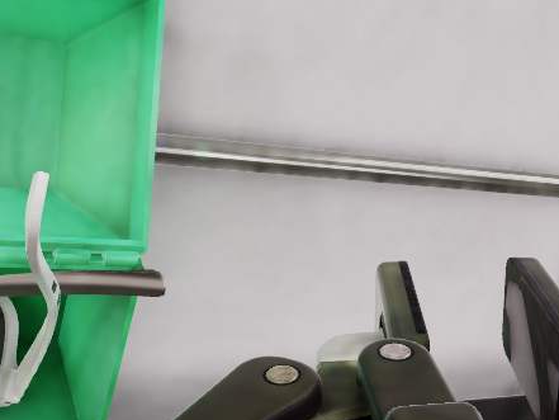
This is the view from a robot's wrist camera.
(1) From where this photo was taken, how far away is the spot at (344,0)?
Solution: Estimated at 0.276 m.
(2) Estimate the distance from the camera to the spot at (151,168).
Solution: Around 0.222 m.
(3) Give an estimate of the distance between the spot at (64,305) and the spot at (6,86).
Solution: ~0.096 m
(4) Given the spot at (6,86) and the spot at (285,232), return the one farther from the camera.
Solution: The spot at (285,232), I'd say.
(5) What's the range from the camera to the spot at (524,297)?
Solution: 0.153 m, roughly.
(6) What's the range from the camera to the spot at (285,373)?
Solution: I'd estimate 0.118 m.
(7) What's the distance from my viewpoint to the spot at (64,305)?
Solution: The camera is 0.295 m from the spot at (64,305).
